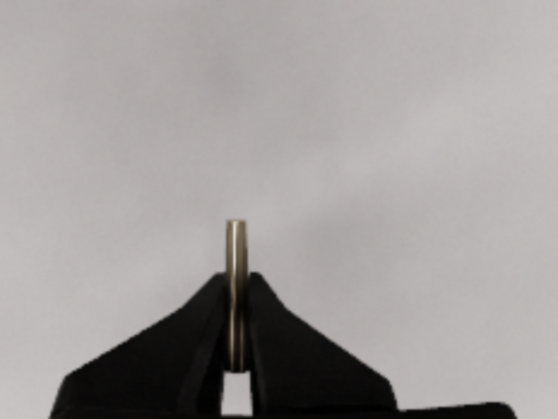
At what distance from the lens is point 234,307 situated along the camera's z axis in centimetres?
14.3

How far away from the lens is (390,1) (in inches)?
6.60

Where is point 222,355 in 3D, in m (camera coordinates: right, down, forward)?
(-0.014, 0.037, 0.141)

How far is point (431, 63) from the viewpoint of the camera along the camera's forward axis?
0.18m

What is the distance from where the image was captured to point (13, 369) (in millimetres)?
226

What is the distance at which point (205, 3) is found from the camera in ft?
0.55

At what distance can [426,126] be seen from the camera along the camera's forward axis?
184 mm

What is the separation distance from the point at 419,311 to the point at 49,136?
5.98 inches

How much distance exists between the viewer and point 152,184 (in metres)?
0.19

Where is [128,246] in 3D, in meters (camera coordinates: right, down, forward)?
(-0.054, 0.014, 0.201)

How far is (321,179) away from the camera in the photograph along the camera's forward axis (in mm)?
192

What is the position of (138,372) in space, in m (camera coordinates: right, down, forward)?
(-0.022, 0.026, 0.085)

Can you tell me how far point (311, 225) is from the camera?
198 millimetres
